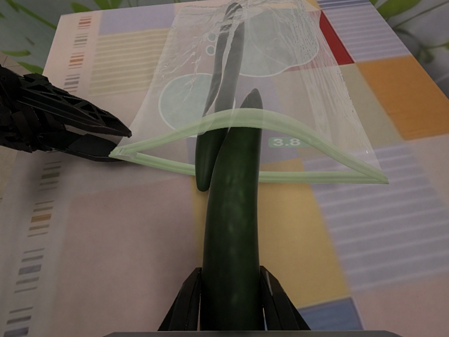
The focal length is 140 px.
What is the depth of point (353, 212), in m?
0.162
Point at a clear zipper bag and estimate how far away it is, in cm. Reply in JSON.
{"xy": [237, 62], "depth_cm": 10.9}
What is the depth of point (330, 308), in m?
0.136
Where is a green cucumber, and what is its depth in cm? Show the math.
Position in the image: (235, 174)
Edge pixels: (204, 229), (257, 228)
Apparent size = √((257 − 204)² + (229 − 228)²) = 53 px
True size ≈ 3.8 cm
Distance = focal length × true size ÷ apparent size = 140 × 3.8 ÷ 53 = 10.0 cm
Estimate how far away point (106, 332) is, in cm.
13.0
